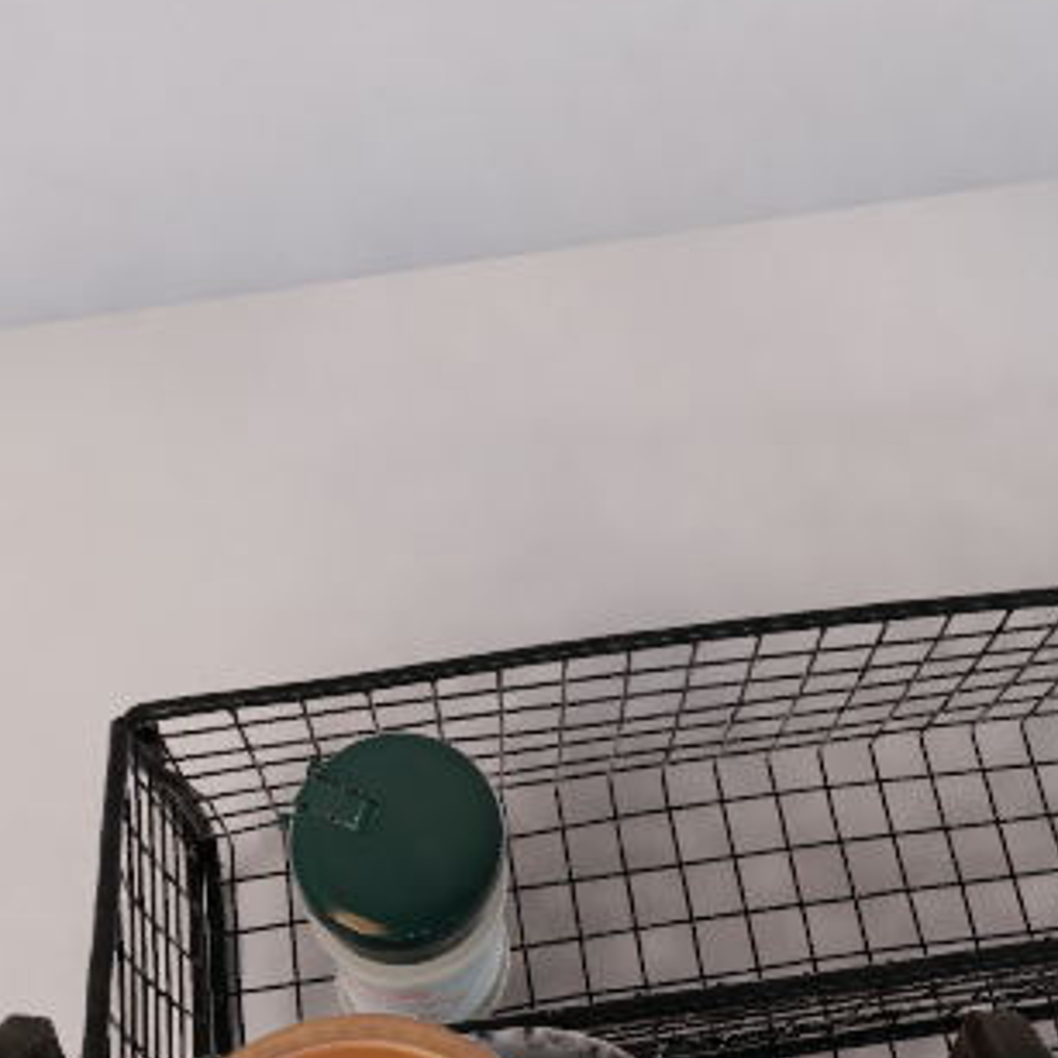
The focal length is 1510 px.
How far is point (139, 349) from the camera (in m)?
0.47
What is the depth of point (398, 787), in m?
0.25
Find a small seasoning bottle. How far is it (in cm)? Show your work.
Location: (418, 908)
Opposite edges: (293, 880), (506, 874)
Size in the image = √((506 - 293)² + (880 - 874)²) = 213 px
True size ≈ 3.5 cm
Distance = focal length · true size / size in the image = 1510 · 3.5 / 213 = 24.8 cm
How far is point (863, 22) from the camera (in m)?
0.43
